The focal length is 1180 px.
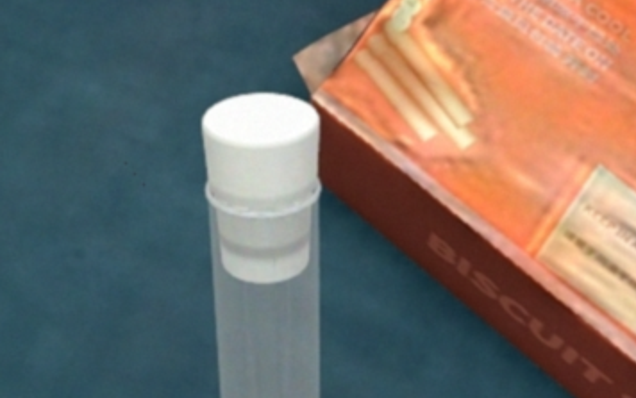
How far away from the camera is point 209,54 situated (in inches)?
14.90

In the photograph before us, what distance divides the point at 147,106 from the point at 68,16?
0.042m

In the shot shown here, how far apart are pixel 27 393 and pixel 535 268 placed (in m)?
0.148

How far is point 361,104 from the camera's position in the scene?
31.6cm

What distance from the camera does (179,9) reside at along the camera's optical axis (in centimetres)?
38.4

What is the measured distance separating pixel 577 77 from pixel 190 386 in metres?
0.138

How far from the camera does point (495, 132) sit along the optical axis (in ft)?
1.031

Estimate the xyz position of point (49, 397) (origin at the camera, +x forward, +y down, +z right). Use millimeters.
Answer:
(335, 57, -77)

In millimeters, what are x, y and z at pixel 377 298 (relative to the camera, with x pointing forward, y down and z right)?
(349, 30, 18)

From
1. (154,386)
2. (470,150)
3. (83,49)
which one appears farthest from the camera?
(83,49)

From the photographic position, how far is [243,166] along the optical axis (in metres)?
0.186

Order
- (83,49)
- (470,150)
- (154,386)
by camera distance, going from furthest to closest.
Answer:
(83,49) > (154,386) > (470,150)

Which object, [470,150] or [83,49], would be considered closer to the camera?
[470,150]

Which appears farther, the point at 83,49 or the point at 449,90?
the point at 83,49

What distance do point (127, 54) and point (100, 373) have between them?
10.4 cm

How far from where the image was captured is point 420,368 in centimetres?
34.1

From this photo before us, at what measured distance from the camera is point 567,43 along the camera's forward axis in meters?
0.325

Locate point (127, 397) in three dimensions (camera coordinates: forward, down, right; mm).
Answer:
(336, 57, -55)

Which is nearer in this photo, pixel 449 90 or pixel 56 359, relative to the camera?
pixel 449 90

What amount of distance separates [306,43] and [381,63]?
2.53 inches

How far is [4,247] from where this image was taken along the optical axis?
1.156 feet

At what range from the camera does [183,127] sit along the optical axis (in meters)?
0.368

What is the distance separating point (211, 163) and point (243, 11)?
20.2cm
